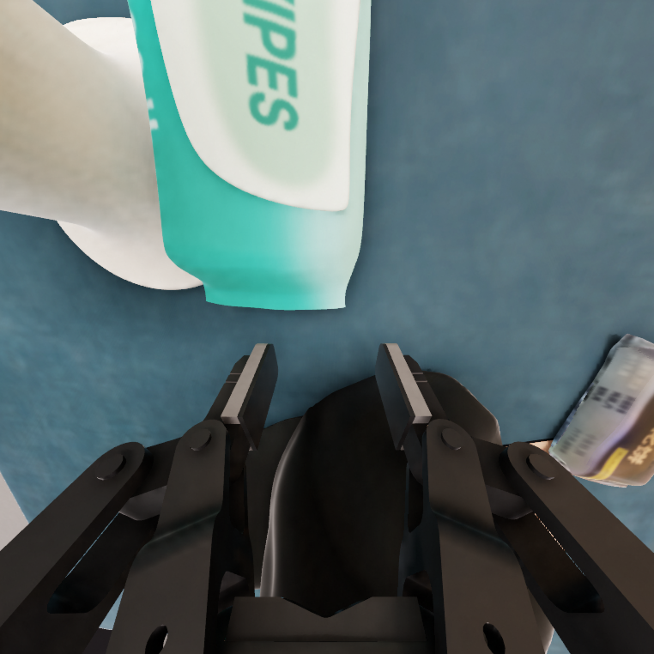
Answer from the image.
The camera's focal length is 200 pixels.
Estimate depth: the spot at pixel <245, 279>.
9.4cm
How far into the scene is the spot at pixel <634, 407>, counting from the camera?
13.3cm
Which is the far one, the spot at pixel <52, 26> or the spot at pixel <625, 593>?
the spot at pixel <52, 26>
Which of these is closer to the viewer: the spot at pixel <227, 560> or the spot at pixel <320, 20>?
the spot at pixel <227, 560>
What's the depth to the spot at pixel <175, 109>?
6.8cm
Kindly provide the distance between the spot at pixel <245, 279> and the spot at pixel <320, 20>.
9.5cm
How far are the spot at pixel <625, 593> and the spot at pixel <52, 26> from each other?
20.2cm
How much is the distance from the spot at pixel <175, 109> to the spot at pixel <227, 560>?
12.9cm
